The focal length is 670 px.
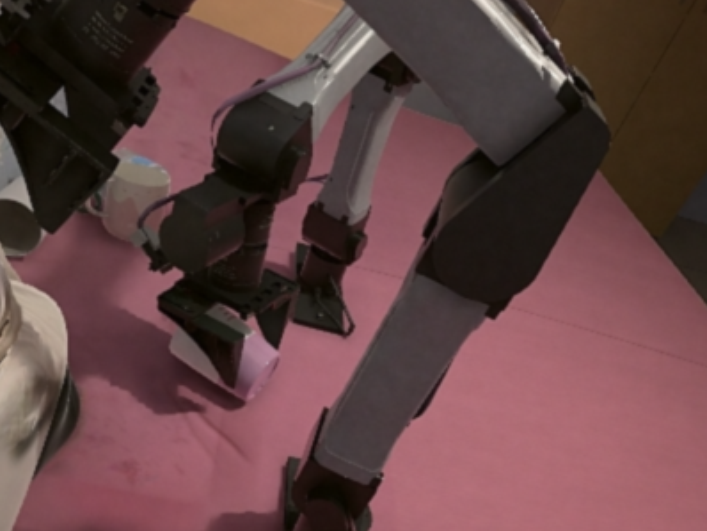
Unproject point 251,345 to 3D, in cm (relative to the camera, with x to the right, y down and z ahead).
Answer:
(-11.4, 9.0, 73.3)

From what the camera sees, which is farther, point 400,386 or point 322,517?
point 322,517

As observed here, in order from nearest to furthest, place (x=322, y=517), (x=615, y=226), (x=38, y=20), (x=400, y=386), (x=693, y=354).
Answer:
(x=38, y=20), (x=400, y=386), (x=322, y=517), (x=693, y=354), (x=615, y=226)

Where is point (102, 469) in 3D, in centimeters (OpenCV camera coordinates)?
(-24.6, 20.0, 61.9)

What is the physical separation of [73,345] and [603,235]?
1.225m

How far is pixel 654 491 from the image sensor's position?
87.4 centimetres

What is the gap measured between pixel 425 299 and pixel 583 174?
0.396 feet

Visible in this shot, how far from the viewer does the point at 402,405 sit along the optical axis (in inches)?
19.22

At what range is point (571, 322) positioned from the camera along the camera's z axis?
3.862 feet

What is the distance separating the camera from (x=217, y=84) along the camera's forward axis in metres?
1.553

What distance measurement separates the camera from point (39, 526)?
55.0 cm

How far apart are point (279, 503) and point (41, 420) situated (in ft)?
1.044

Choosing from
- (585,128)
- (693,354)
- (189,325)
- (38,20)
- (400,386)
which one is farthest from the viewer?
(693,354)

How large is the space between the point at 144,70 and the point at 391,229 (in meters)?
0.845

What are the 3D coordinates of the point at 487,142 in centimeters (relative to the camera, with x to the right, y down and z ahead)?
(7.3, -6.7, 38.4)

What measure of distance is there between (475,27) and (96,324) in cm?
59.4

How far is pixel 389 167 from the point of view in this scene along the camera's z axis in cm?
151.0

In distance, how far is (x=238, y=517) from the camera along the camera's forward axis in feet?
2.065

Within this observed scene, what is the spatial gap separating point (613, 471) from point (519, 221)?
2.054 ft

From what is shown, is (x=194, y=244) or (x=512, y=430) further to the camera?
(x=512, y=430)

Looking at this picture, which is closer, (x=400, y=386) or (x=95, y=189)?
(x=95, y=189)

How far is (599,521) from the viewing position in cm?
79.4

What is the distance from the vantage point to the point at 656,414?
3.358 ft
